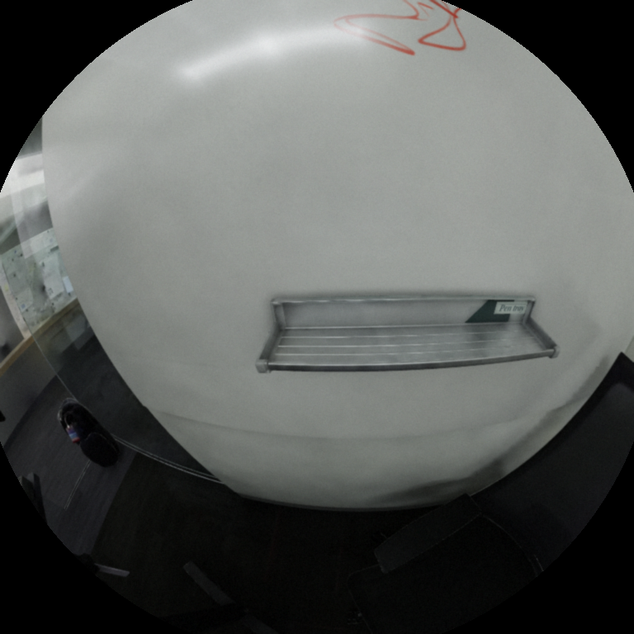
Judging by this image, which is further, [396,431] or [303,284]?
[396,431]

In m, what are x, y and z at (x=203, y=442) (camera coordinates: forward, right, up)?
(0.538, -0.317, -0.349)

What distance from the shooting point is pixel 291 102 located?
0.438 feet

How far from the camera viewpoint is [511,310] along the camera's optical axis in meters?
0.201

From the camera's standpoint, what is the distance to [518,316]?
0.668 feet

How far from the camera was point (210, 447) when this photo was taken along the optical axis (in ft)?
1.801

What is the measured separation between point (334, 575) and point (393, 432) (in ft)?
3.103

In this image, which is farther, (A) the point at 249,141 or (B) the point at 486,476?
(B) the point at 486,476

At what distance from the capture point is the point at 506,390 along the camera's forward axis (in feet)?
0.900

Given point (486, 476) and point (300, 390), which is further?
point (486, 476)

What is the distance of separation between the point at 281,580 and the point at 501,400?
114.6 cm

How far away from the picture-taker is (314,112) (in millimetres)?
138

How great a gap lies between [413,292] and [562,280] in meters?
0.213

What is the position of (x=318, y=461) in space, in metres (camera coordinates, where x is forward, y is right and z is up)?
(0.494, 0.003, -0.351)

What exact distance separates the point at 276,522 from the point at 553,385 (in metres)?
1.205

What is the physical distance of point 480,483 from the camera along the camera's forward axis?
23.58 inches

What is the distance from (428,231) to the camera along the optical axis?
7.11 inches
